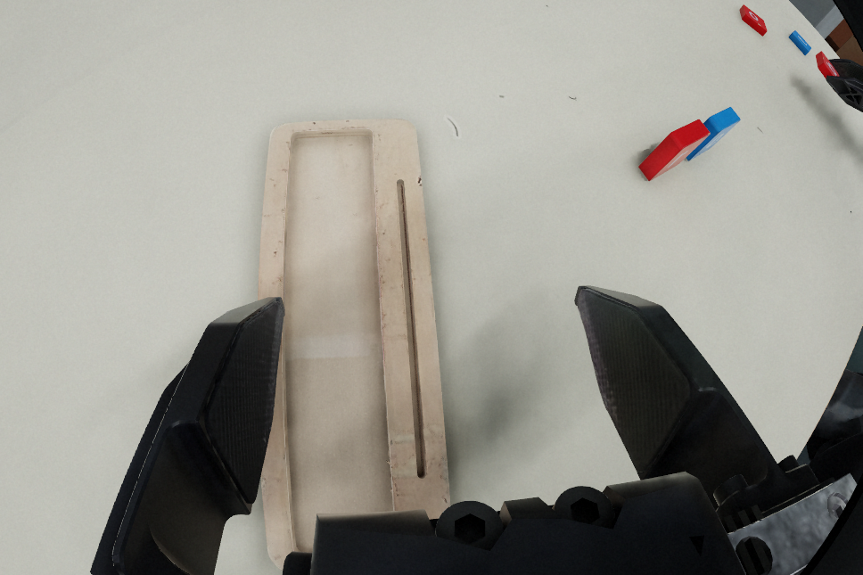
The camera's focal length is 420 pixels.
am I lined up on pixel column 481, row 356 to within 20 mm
Nope.
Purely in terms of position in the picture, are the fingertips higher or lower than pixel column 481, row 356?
Higher.
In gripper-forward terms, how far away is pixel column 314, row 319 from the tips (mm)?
28 mm.
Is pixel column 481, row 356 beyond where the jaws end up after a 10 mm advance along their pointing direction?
Yep.
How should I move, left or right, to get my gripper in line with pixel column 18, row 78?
Left.
